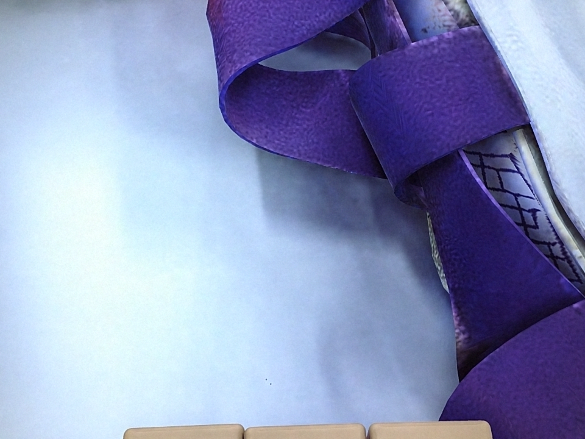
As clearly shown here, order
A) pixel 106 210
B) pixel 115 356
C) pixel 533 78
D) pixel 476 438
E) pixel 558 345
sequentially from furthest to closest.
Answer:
pixel 106 210
pixel 115 356
pixel 533 78
pixel 558 345
pixel 476 438

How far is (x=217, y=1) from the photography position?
269 millimetres

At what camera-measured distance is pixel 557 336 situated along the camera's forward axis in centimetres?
22.0

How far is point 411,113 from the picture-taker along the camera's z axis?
0.239 m

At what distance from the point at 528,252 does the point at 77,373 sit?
13.5 centimetres

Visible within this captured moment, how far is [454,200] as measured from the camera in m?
0.241

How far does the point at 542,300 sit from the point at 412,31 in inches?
3.51

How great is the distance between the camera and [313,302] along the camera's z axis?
0.910 feet

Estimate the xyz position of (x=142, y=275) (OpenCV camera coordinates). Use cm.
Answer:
(-4.7, 1.8, 28.2)

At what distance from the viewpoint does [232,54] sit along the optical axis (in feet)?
0.848

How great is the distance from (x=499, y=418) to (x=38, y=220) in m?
0.162

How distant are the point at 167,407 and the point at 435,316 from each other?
0.280 ft

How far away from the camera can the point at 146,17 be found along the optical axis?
0.337 meters

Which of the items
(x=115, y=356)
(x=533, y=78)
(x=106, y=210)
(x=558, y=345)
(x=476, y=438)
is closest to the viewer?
(x=476, y=438)

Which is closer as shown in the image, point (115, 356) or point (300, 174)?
point (115, 356)

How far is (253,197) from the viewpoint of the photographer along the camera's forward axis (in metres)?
0.297

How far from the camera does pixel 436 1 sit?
0.255 meters

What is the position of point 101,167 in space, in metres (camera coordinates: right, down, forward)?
(-0.065, -0.018, 0.303)

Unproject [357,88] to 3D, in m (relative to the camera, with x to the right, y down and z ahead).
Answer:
(0.018, -0.036, 0.250)

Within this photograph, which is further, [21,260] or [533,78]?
[21,260]

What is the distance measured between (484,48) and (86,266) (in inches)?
5.45

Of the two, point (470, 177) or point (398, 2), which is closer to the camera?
point (470, 177)

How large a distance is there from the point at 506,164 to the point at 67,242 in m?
0.140
